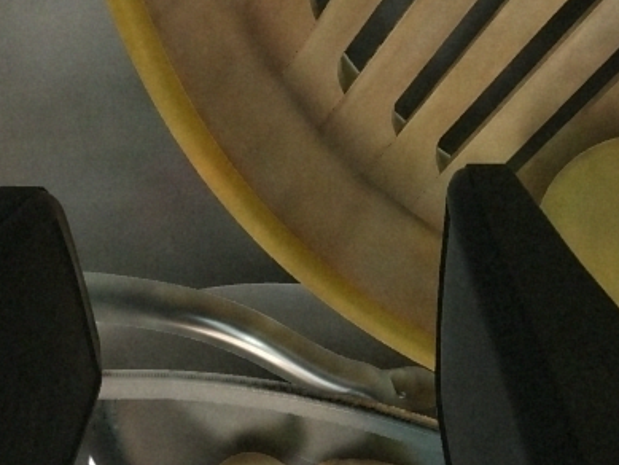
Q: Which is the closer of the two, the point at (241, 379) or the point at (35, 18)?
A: the point at (241, 379)
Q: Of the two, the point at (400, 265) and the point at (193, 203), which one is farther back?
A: the point at (193, 203)
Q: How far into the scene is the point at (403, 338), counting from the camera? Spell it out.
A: one hundred fifty-four millimetres
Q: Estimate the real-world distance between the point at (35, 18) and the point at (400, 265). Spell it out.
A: one hundred twenty-one millimetres
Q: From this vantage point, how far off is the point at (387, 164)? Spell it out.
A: one hundred seventy-seven millimetres
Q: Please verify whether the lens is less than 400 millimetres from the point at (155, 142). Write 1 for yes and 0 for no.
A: 1
